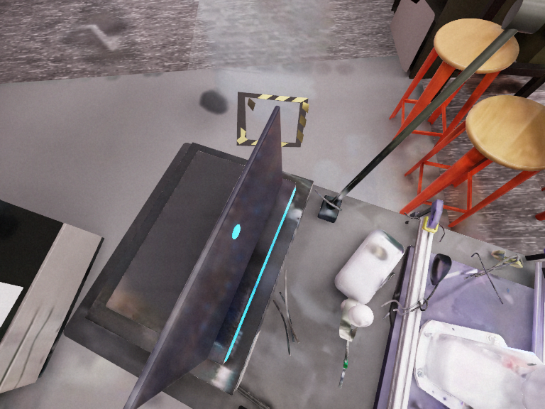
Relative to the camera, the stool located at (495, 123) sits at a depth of 36 inches.
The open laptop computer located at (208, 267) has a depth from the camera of 12 inches.
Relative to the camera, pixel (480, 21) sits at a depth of 44 inches.
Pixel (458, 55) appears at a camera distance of 42 inches.
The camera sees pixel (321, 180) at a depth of 63 inches.
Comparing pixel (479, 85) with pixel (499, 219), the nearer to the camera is pixel (479, 85).
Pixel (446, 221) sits 56 inches from the camera.
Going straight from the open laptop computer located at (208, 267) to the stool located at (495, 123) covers 46 inches.
